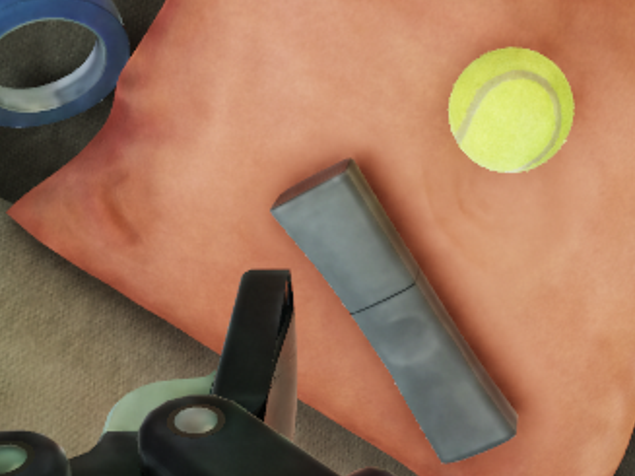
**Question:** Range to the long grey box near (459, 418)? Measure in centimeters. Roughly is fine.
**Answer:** 63

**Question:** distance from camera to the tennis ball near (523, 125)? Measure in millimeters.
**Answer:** 533

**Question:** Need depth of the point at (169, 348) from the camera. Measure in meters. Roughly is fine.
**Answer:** 0.70

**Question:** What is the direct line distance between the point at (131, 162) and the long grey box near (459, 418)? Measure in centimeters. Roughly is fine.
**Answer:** 24

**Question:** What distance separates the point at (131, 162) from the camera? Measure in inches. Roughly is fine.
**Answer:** 25

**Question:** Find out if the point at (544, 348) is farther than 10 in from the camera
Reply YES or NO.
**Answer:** YES.

